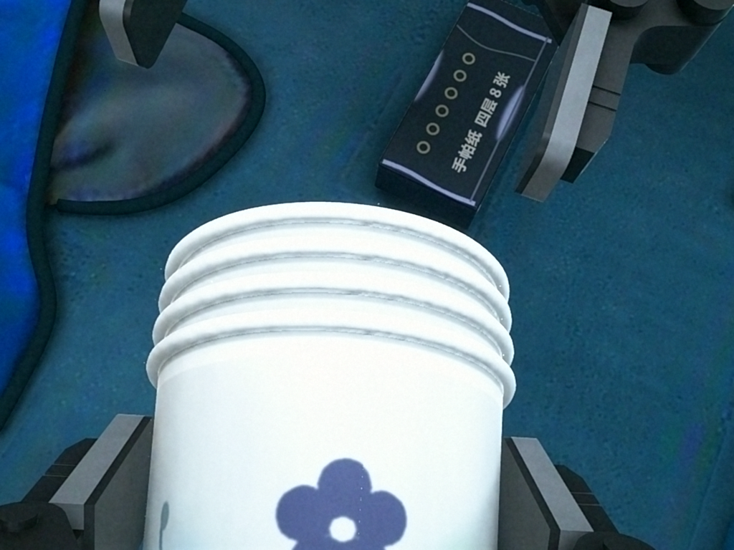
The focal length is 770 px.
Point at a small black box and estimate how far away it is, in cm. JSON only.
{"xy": [439, 167], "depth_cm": 35.8}
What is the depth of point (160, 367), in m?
0.14
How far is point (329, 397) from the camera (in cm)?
11.7
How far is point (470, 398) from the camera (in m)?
0.13
